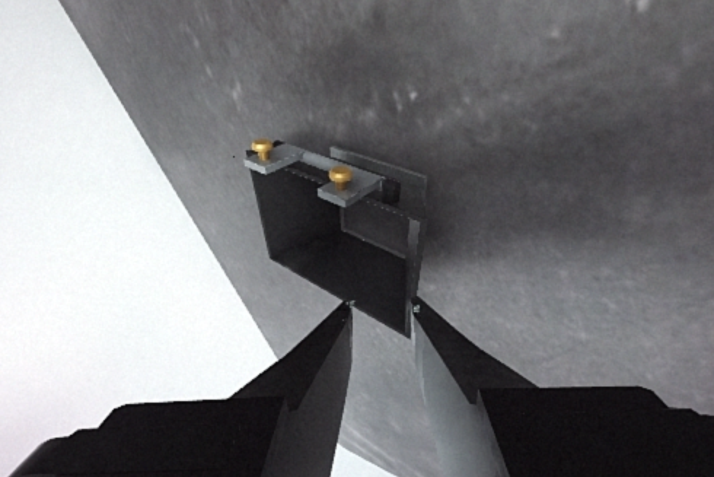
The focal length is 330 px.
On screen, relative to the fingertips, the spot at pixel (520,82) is higher.
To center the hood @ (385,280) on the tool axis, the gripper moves 0.4 centimeters to the right and 3.7 centimeters down.
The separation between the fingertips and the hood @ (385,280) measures 10.0 centimeters.
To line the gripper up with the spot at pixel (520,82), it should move 6.0 centimeters to the right and 7.9 centimeters up.
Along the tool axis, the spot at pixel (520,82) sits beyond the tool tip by 5.6 centimeters.
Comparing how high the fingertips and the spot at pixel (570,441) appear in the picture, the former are higher.
